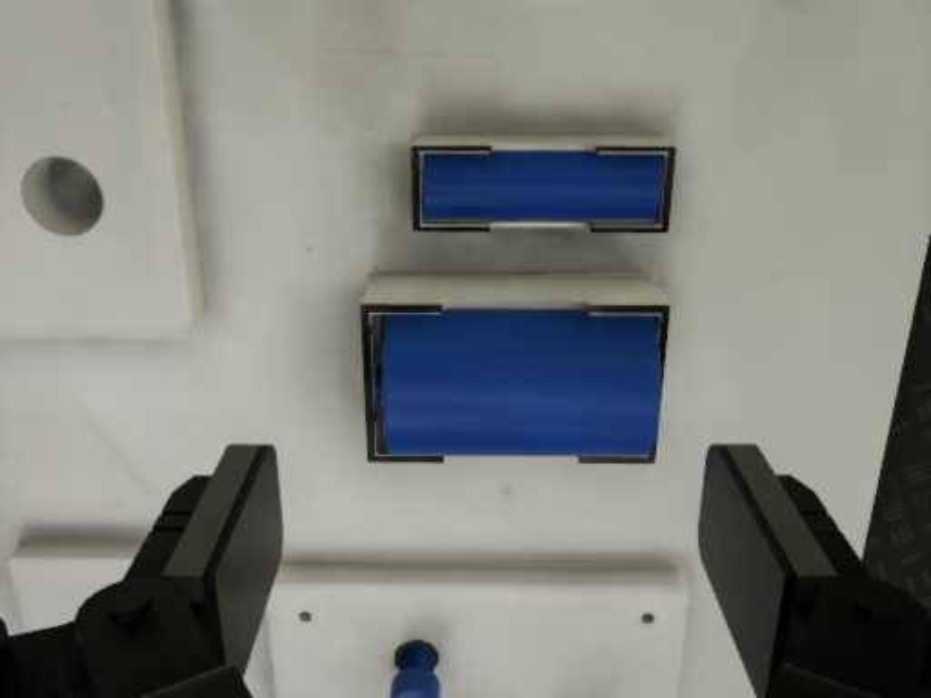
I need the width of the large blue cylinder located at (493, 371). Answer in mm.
Best guess: 32 mm.
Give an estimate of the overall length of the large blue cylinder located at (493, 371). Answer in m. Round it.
Looks like 0.06 m.
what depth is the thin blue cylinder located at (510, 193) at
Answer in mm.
The depth is 190 mm.
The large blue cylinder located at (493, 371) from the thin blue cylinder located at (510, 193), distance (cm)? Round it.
About 4 cm apart.
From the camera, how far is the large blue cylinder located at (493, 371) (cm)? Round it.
About 19 cm.
